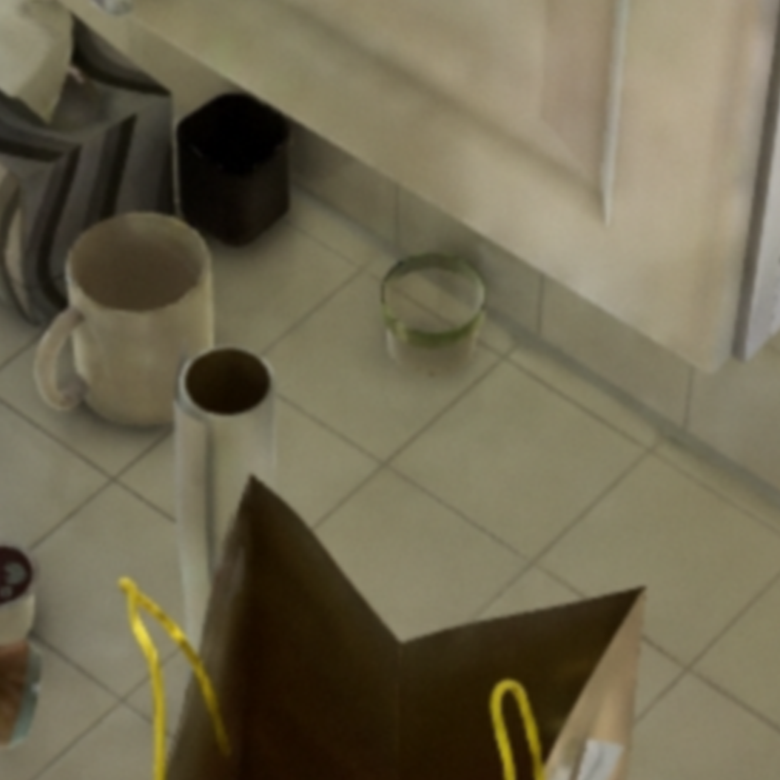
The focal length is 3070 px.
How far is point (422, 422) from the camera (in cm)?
182.2
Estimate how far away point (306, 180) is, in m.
1.933
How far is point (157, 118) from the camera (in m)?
1.821
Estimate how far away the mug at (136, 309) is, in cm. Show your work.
Physical size ≈ 12.5 cm
Opposite edges: (103, 415), (167, 216)
Size in the image = √((167 − 103)² + (415 − 216)²) = 209 px
Depth = focal length × physical size ÷ size in the image = 3070 × 12.5 ÷ 209 = 183.6 cm
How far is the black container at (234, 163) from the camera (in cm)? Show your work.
Physical size ≈ 9.7 cm
Opposite edges: (233, 93), (233, 246)
Size in the image = 246 − 93 = 153 px
Depth = focal length × physical size ÷ size in the image = 3070 × 9.7 ÷ 153 = 194.6 cm
